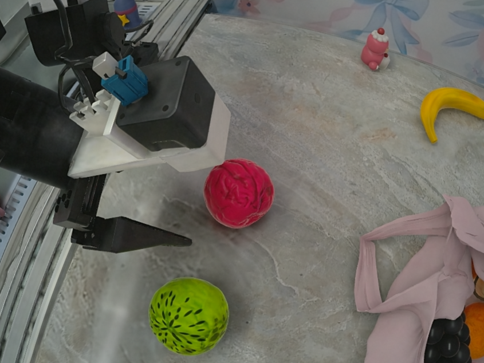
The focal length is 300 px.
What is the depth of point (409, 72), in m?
0.417
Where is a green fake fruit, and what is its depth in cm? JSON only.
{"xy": [181, 323], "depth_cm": 19.8}
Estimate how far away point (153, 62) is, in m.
0.410
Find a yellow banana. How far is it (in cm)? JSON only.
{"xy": [457, 95], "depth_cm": 35.5}
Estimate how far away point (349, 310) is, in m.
0.255
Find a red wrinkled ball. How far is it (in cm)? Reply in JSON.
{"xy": [238, 186], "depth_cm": 25.2}
